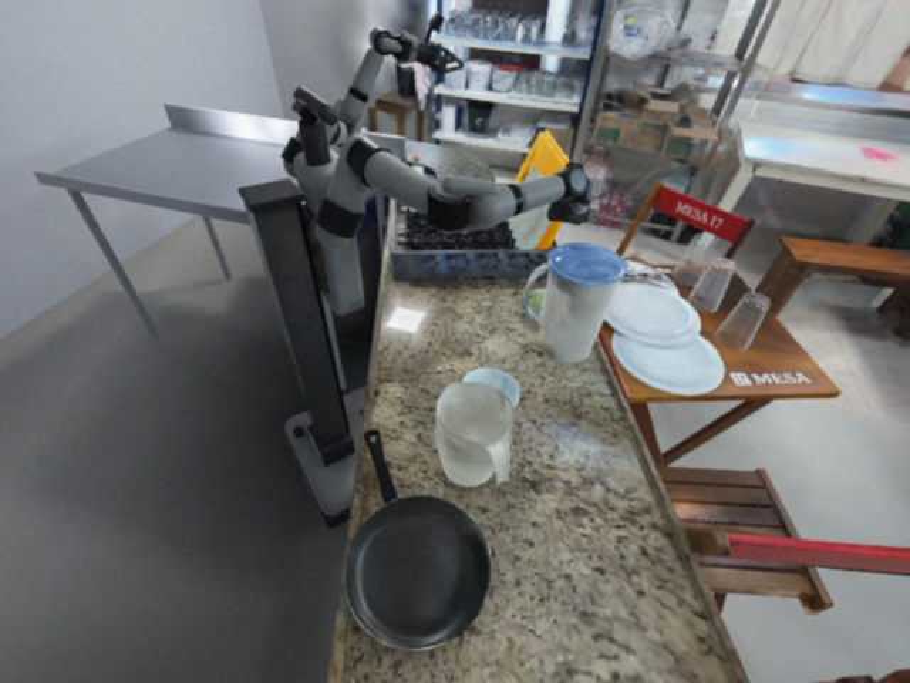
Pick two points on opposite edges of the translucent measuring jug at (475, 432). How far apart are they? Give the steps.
True size ≈ 11.8 cm
Opposite edges: (438, 429), (507, 435)
Apparent size = √((507 - 438)² + (435 - 429)²) = 69 px
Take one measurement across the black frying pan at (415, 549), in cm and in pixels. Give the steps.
True size ≈ 22.4 cm
Opposite edges: (355, 533), (490, 554)
Apparent size = √((490 - 355)² + (554 - 533)²) = 137 px
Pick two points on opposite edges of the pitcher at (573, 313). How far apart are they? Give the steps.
True size ≈ 19.6 cm
Opposite edges: (524, 293), (601, 325)
Apparent size = √((601 - 524)² + (325 - 293)²) = 83 px
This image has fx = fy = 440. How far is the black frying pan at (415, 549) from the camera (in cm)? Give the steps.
Distance = focal length × true size / apparent size = 440 × 22.4 / 137 = 71.9 cm
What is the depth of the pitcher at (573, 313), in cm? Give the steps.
Distance = focal length × true size / apparent size = 440 × 19.6 / 83 = 103.9 cm
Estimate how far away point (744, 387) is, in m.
1.05
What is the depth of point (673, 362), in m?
1.08
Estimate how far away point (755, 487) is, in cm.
113.3
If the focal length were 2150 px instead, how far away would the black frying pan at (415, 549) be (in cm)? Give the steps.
Distance = focal length × true size / apparent size = 2150 × 22.4 / 137 = 351.5 cm
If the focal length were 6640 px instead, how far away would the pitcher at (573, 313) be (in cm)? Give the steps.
Distance = focal length × true size / apparent size = 6640 × 19.6 / 83 = 1568.0 cm
